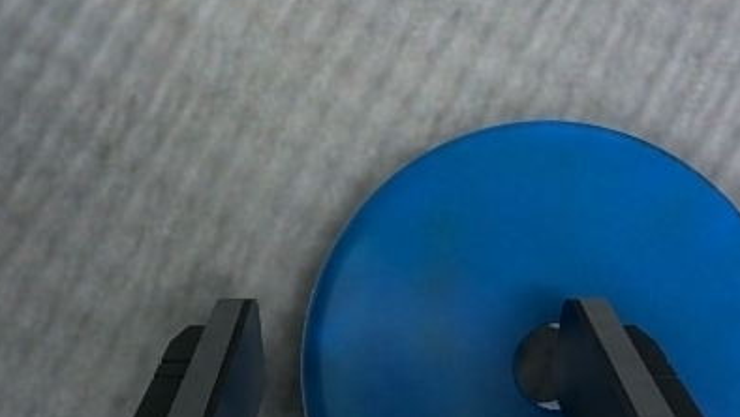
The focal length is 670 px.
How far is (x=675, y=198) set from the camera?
14.0 cm

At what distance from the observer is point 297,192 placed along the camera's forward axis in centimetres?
15.4

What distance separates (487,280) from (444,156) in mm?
27

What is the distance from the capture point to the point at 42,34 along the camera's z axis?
0.159m

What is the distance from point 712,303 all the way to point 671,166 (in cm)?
3.0

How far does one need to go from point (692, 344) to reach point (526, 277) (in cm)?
3.7

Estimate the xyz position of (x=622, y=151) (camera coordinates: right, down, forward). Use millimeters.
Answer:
(53, -12, 141)

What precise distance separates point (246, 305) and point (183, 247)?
0.039m

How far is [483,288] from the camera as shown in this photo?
135mm

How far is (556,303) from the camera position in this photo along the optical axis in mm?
135

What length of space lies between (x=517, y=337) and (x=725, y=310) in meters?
0.044

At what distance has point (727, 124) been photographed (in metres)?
0.158

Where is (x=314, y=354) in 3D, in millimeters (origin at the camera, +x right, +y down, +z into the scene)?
(-11, 30, 132)

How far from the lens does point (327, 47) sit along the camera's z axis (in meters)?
0.160

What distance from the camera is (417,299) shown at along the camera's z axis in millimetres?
135

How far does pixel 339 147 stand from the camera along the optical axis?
0.512 feet

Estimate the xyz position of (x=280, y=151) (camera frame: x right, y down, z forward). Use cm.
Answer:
(-2.0, -1.3, 15.5)
